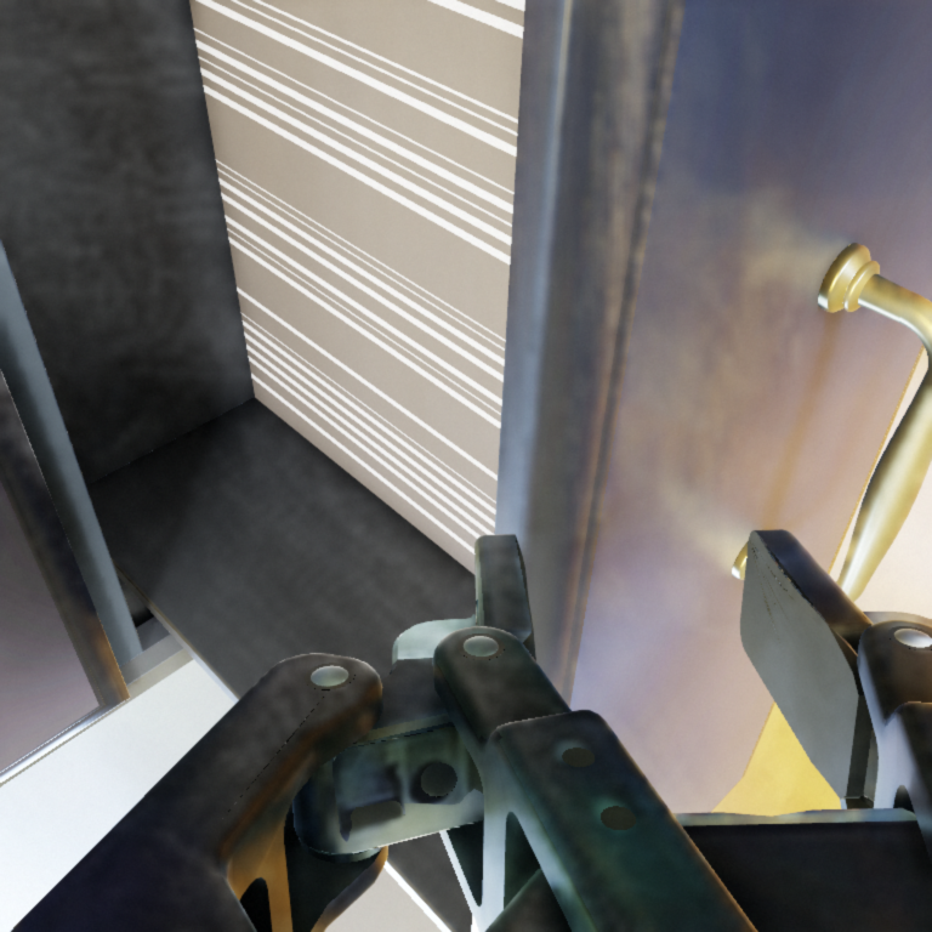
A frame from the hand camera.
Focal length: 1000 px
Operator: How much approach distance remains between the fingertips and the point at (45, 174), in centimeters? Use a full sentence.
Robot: The forward offset of the point at (45, 174) from the gripper's fingertips along the gripper's pointing direction is 36.5 centimeters.
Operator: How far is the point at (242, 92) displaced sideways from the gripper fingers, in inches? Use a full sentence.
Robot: Centering the tool tip on the point at (242, 92) calls for a sideways translation of 5.1 inches left.
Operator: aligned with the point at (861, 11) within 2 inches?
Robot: no
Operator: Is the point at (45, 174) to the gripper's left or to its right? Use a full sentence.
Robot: Horizontally, the point at (45, 174) is offset from the gripper to the left.
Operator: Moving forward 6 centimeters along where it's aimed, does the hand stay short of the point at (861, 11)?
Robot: no
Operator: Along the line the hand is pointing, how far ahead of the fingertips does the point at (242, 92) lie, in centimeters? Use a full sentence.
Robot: Looking down the gripper's axis, the fingertips are behind the point at (242, 92) by 38.7 centimeters.
